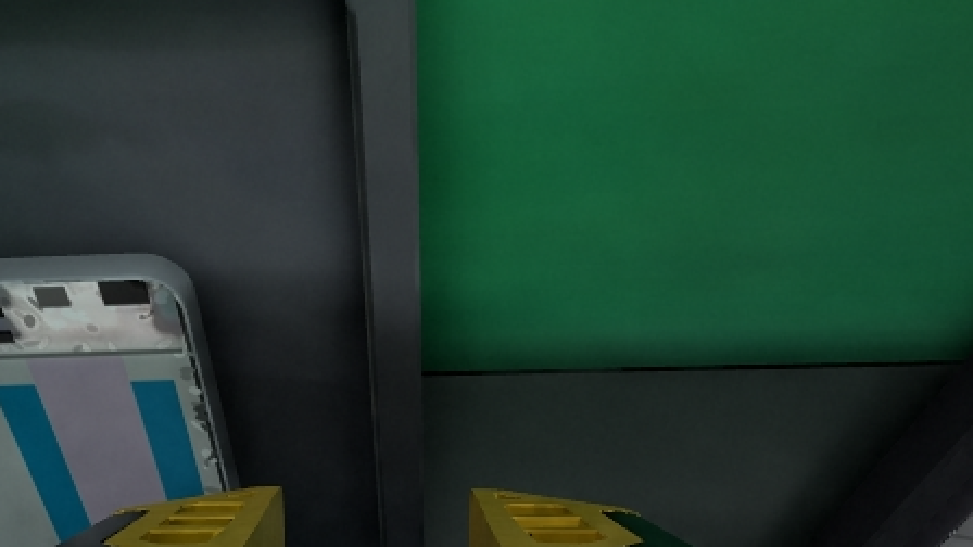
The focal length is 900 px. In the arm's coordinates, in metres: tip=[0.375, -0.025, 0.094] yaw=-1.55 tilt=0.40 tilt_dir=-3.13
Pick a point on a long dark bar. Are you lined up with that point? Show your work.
Long dark bar: pixel (889, 495)
Going straight down, the gripper lands at: (377, 444)
Error right in the picture ≈ 0.121 m
Error up in the picture ≈ -0.022 m
Picture right, in the arm's axes = (cos(yaw), sin(yaw)) = (cos(-1.55), sin(-1.55)) = (0.021, -1.000)
Picture up, in the arm's axes = (-sin(yaw), cos(yaw)) = (1.000, 0.021)
Move = error right * picture right + error up * picture up = 0.121 * (0.021, -1.000) + (-0.022) * (1.000, 0.021) = (-0.019, -0.121) m
Target = tip + move = (0.375, -0.025) + (-0.019, -0.121) = (0.356, -0.146) m
Length of the move = sqrt((-0.019)^2 + (-0.121)^2) = 0.122 m
Lined up (within 0.02 m)? 0.122 >= 0.02, so no
